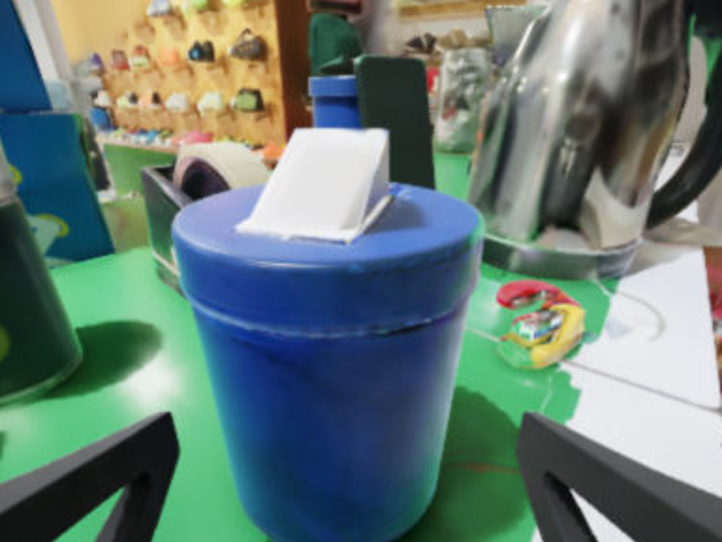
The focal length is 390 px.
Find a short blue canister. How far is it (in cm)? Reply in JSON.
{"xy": [345, 431], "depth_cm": 9.9}
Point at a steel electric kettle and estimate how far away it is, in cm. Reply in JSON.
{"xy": [598, 38], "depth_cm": 25.4}
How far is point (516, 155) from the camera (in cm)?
30.1
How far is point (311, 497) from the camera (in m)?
0.11
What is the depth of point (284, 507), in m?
0.12
